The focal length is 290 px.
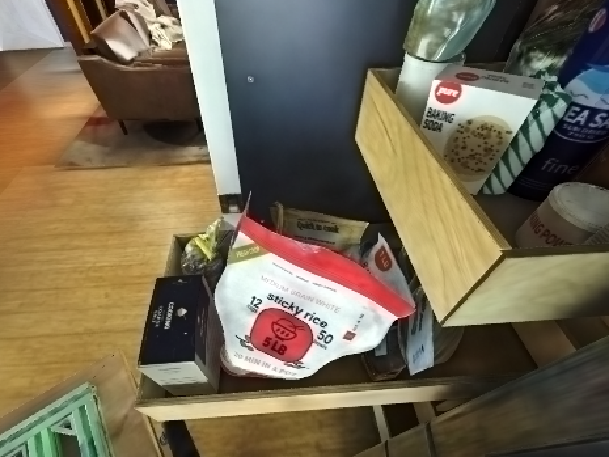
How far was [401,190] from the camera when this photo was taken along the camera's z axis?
340 mm

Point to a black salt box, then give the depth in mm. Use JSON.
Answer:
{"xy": [172, 354], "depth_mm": 358}

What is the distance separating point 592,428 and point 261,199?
518mm

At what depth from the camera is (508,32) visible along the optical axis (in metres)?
0.452

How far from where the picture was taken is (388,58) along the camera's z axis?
17.16 inches

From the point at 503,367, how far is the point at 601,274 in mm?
410

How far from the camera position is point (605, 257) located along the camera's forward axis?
21.8cm

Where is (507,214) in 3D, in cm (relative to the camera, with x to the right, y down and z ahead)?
(21.7, -1.5, 35.8)

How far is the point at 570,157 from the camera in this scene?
0.332 metres

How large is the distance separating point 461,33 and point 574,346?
48.5cm

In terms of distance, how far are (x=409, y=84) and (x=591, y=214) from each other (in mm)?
226

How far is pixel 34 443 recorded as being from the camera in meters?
0.464

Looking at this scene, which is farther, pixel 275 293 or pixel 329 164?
pixel 329 164

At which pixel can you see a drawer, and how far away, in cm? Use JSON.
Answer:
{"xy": [574, 279], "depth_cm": 23.7}

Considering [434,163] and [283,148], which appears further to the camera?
[283,148]

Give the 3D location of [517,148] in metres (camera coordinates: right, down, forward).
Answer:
(0.212, -0.082, 0.335)

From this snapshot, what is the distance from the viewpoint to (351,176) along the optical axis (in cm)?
58.5

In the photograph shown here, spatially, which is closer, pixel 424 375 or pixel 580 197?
pixel 580 197

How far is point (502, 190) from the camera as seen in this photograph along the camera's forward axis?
14.83 inches
